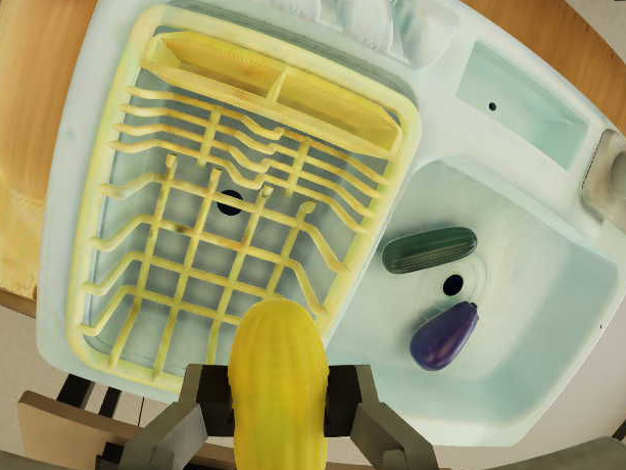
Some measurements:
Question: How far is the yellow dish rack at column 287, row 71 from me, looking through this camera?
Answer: Roughly 14.0 cm.

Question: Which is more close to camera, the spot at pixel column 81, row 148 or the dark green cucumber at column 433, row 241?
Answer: The spot at pixel column 81, row 148.

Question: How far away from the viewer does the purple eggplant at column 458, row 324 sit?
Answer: Roughly 24.9 cm.

